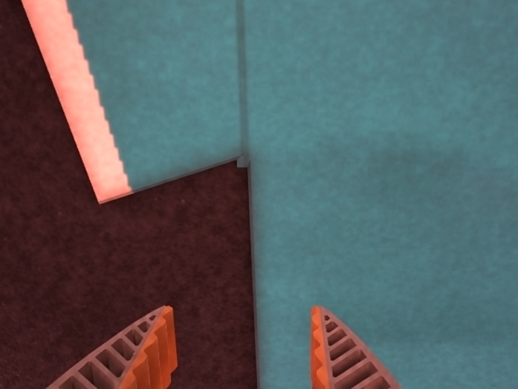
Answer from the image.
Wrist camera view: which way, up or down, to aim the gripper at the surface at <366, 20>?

In the picture, up.

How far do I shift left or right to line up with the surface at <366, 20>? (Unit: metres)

Maybe 0.033 meters right.

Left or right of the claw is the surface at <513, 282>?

The surface at <513, 282>? right.

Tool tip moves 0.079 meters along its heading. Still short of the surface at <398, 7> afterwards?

No

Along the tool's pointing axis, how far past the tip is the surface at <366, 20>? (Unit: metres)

0.041 meters along the approach axis.

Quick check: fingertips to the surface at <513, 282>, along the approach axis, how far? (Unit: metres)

Around 0.043 meters to go.

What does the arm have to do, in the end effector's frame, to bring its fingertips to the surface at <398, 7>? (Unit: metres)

Move the gripper 0.042 meters right, 0.080 meters up and 0.041 meters forward.

